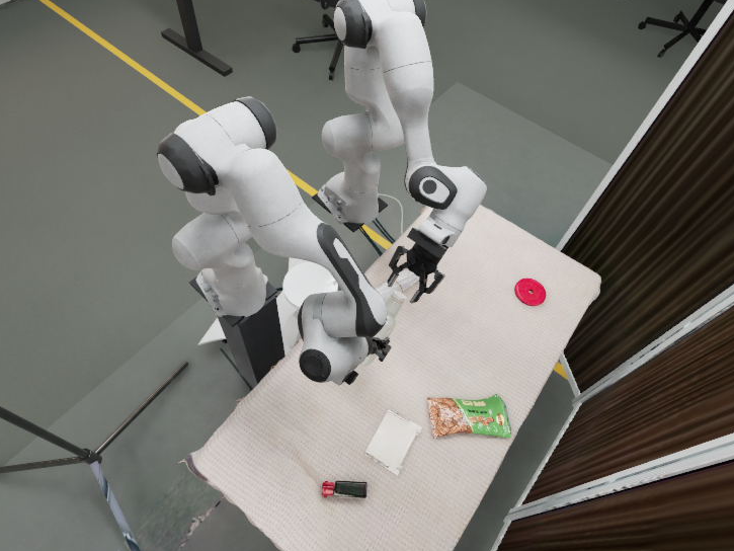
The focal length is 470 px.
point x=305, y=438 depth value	1.2 m.
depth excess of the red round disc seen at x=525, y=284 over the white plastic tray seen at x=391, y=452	0.3 m.
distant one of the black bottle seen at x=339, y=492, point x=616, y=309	Point x=616, y=309.
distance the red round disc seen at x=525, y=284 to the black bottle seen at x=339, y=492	0.8 m.
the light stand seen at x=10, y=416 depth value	1.2 m.
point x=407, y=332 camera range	1.4 m.
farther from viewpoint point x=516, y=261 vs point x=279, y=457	Point x=516, y=261.
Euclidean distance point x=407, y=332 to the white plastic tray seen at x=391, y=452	0.3 m.
